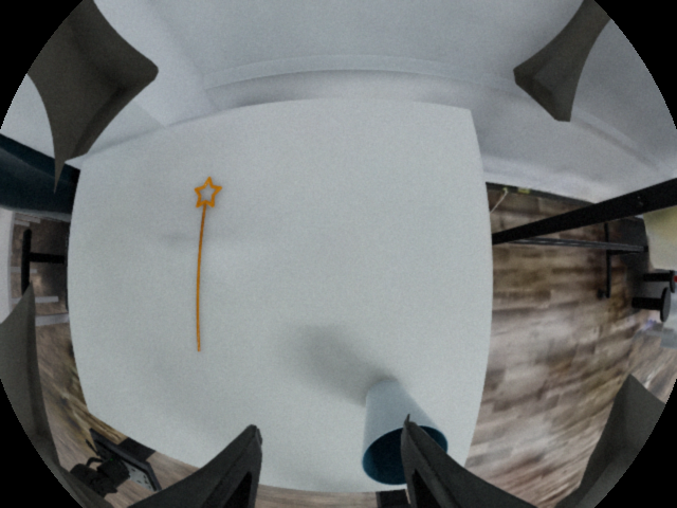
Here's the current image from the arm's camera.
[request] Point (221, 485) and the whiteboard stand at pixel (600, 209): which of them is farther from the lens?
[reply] the whiteboard stand at pixel (600, 209)
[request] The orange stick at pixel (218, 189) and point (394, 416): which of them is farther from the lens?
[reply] the orange stick at pixel (218, 189)
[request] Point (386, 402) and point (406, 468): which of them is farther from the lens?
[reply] point (386, 402)
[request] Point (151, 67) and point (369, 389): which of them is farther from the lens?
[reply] point (369, 389)
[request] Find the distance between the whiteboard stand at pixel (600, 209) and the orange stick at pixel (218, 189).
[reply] 62.3 cm
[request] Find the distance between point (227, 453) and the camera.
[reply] 5.6 cm
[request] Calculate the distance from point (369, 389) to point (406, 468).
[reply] 23.0 cm
